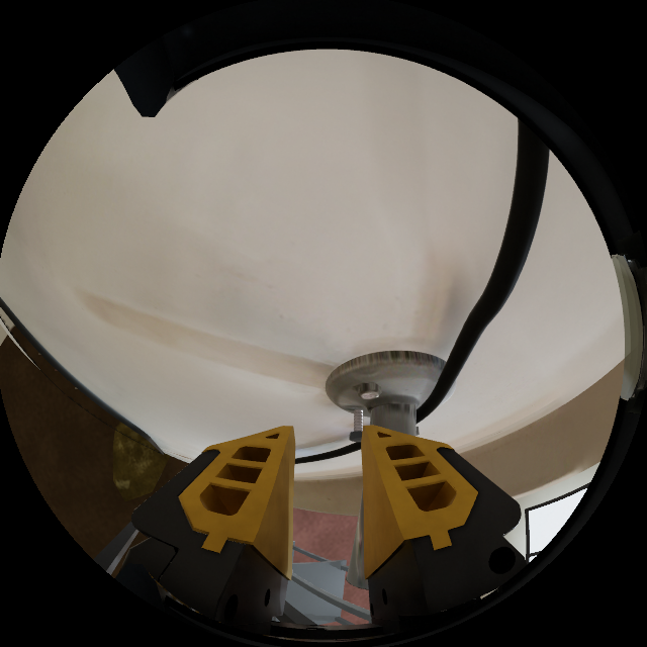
For this photo, is the black cable seen at (525, 210) or the surface at (392, 423) closer to the camera? Answer in a sentence.

The nearer one is the black cable seen at (525, 210).

Taking 20 centimetres as the threshold, is the surface at (446, 381) beyond it from the camera? Reply YES or NO.

NO

Does the surface at (469, 343) fall at a range of less than 20 centimetres from the camera? Reply YES or NO.

YES

What's the depth to the surface at (343, 396), in cm? Tell me briefly.

Roughly 11.9 centimetres.

Depth of the surface at (394, 377) from the viewer, in cm? Tell me briefly.

Around 9.6 centimetres.

Give the depth of the surface at (383, 398) relative to the camera. Report lengths in cm. Tell me briefly.

10.9 centimetres or so.

